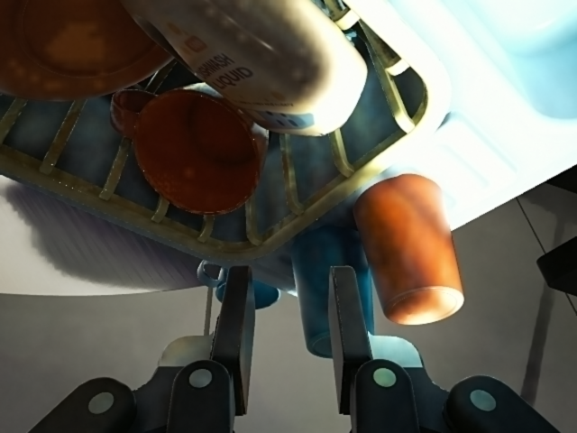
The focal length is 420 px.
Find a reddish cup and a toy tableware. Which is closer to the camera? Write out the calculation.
Reddish cup: at (389, 231), depth ≈ 16.8 cm
Toy tableware: at (205, 176), depth ≈ 21.6 cm
Comparison: 16.8 < 21.6
Answer: reddish cup
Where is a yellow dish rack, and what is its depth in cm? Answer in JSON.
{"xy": [412, 48], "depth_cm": 13.3}
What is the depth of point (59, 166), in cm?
17.9
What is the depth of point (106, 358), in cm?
73.3
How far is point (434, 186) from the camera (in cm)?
18.1
